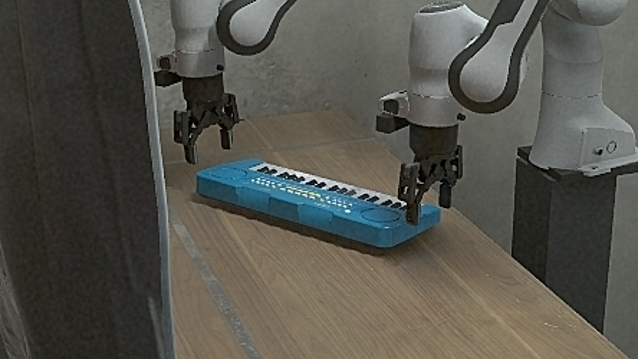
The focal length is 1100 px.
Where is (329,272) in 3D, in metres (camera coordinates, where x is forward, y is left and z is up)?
(1.690, -0.017, -0.143)

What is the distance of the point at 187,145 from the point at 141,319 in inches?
52.83

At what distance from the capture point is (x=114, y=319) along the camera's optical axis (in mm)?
671

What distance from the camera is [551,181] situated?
80.72 inches

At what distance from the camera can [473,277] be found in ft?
5.457

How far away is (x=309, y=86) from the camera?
2.461 metres

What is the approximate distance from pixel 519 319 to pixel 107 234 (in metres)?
0.990

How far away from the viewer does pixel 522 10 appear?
148.3cm

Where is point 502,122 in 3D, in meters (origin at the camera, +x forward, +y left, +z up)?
(2.629, -0.439, 0.135)

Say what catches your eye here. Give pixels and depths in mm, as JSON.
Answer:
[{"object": "blue toy piano", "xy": [303, 210], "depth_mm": 1816}]

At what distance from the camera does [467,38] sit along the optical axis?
160.9 cm

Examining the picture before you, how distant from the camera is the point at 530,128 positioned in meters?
2.657

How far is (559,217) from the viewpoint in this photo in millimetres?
2079
